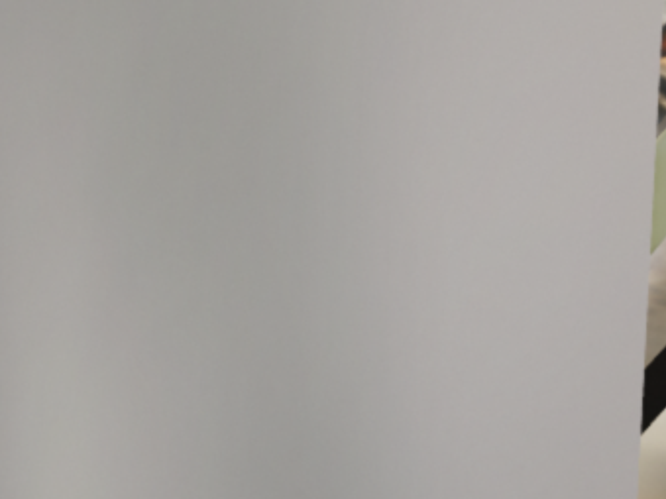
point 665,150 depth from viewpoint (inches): 44.9
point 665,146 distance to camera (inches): 44.9
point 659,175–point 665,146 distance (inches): 0.3
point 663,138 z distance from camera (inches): 44.9
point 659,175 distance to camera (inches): 44.8
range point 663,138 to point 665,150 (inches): 0.1
